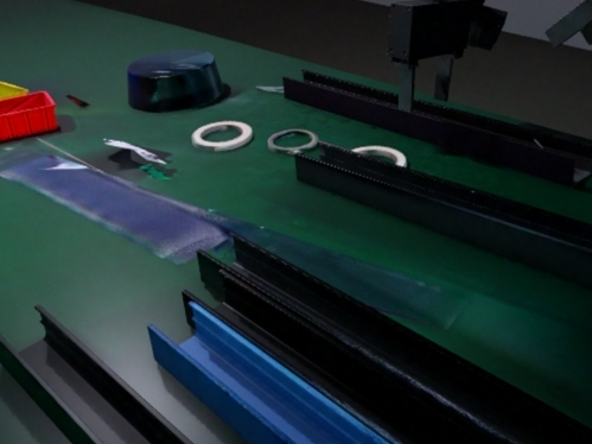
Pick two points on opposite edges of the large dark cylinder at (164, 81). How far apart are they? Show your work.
Physical size ≈ 19.0 cm
Opposite edges: (127, 86), (219, 75)
Size in the image = sqrt((219 - 127)^2 + (86 - 75)^2) = 93 px
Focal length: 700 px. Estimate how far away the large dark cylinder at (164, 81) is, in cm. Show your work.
Distance = focal length * physical size / size in the image = 700 * 19.0 / 93 = 143.0 cm
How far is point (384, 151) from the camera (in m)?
1.138
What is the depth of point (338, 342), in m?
0.674
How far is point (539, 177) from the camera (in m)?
1.031
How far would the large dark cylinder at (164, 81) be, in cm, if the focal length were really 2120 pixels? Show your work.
Distance = focal length * physical size / size in the image = 2120 * 19.0 / 93 = 433.1 cm
